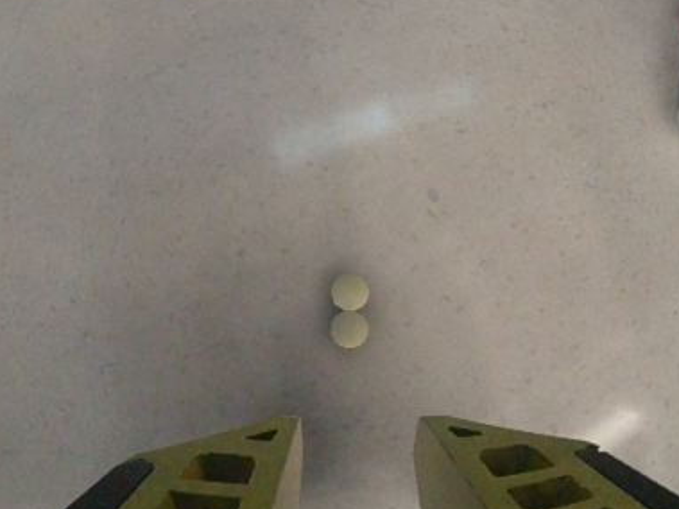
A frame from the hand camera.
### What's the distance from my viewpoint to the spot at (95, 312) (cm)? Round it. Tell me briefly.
12 cm or so.

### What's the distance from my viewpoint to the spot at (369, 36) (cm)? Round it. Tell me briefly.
15 cm or so.

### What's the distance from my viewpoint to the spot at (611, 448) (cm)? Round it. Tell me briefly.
12 cm or so.

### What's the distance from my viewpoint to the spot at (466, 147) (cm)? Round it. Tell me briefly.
14 cm or so.

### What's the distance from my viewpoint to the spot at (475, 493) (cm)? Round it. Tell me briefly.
5 cm or so.

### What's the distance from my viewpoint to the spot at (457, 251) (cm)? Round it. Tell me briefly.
13 cm or so.

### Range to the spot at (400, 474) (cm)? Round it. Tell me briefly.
Somewhere near 12 cm.

